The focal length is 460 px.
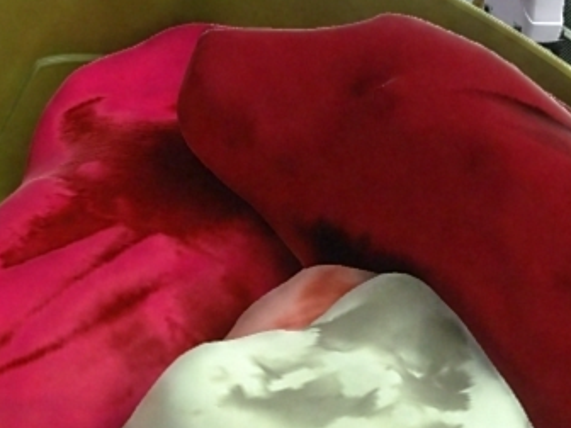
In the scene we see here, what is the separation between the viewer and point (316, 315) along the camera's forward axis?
0.292 ft

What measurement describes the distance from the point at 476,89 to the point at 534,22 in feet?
1.04

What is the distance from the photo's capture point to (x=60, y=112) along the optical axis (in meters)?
0.17

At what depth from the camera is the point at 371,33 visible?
0.11 meters

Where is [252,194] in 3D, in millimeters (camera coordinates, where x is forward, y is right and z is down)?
(118, -8, -5)

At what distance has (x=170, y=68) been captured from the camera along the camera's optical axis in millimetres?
181

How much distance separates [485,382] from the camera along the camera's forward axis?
0.07 meters

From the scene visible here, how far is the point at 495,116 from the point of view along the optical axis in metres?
0.08

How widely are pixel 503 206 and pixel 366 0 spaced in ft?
0.41

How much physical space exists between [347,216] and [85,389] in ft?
0.21

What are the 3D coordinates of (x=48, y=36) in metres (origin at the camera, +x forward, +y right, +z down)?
(0.187, -0.111, -0.084)

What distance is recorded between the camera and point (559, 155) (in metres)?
0.08

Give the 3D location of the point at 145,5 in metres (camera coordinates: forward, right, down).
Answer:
(0.201, -0.066, -0.101)

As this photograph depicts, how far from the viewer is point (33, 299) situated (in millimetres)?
89

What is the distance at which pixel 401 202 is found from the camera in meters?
0.09
